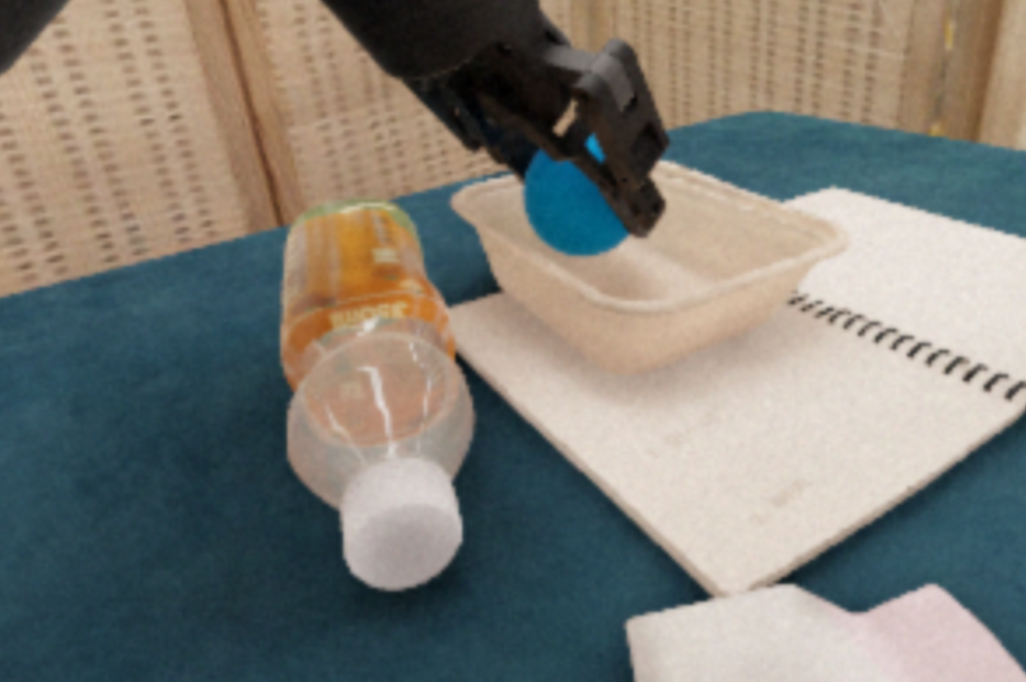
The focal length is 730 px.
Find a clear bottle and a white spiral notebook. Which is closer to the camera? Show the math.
Clear bottle: at (351, 389), depth: about 21.6 cm
White spiral notebook: at (891, 403), depth: about 27.0 cm
Comparison: 21.6 < 27.0
Closer: clear bottle
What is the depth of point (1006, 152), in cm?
57.3
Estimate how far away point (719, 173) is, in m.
0.568
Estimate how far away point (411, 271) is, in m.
0.281
